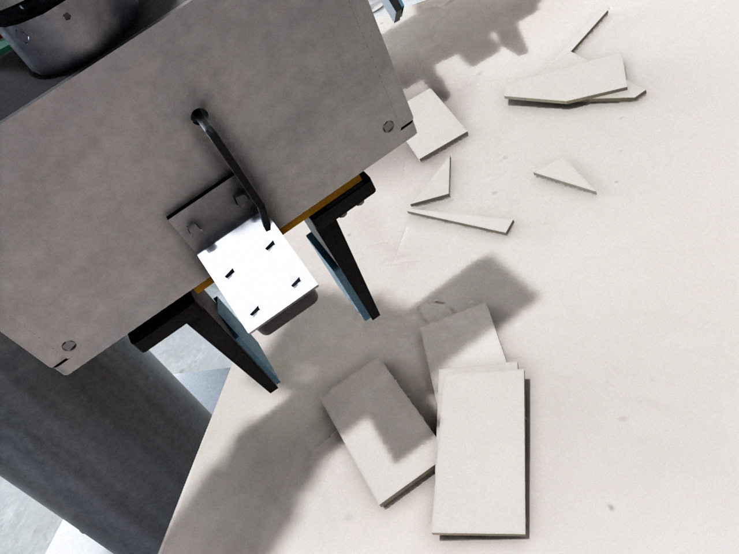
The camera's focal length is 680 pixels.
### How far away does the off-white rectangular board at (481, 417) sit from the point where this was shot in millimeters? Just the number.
289

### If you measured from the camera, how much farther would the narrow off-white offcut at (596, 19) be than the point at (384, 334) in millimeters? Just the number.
101

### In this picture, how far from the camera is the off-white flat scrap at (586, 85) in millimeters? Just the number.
416

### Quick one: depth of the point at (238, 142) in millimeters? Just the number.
215

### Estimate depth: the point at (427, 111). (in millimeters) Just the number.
480

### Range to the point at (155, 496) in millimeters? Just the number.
593

